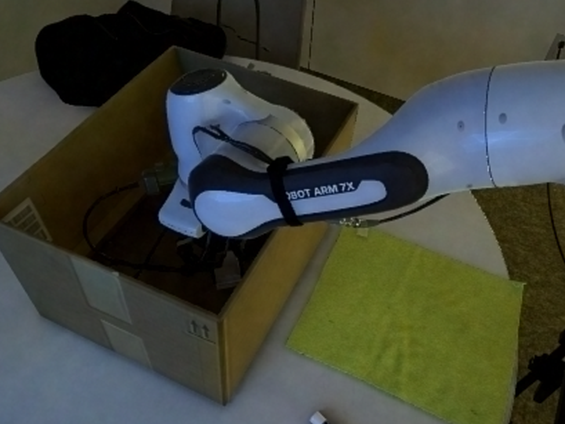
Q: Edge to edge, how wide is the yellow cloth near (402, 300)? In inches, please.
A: 14.1 in.
